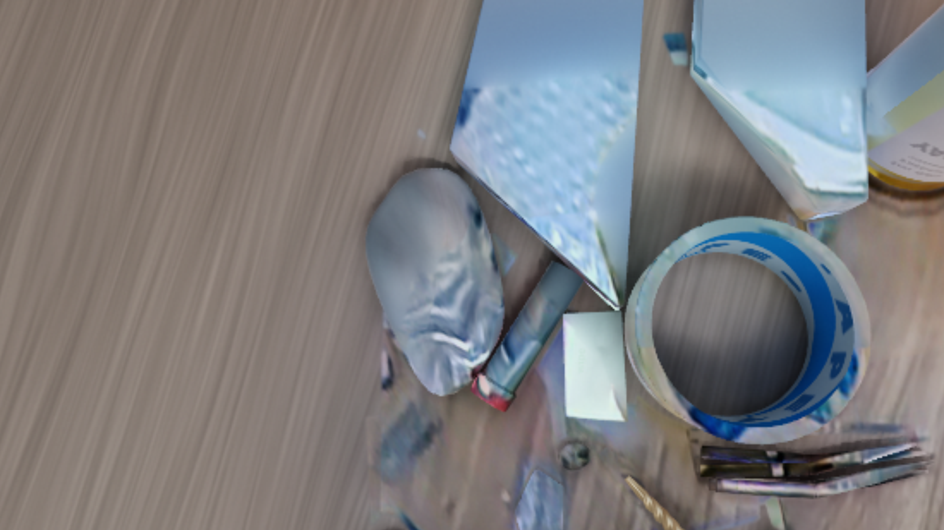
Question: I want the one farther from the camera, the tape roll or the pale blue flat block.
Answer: the pale blue flat block

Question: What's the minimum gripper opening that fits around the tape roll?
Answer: roughly 0.092m

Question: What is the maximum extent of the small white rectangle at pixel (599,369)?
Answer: roughly 0.051m

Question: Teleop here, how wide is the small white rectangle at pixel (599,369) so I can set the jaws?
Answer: roughly 0.028m

